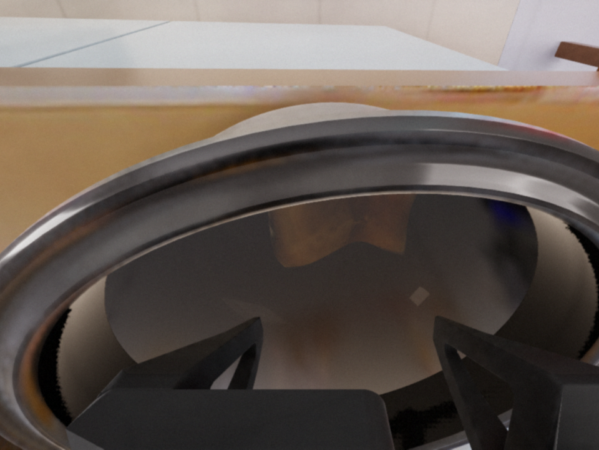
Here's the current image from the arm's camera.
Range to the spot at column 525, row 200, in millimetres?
59 millimetres

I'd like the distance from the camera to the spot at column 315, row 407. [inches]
2.6 inches

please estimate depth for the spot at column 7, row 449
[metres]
0.449 metres

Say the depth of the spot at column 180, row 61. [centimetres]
32.1 centimetres

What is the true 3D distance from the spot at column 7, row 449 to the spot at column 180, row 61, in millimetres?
569 millimetres

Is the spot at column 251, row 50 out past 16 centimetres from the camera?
yes

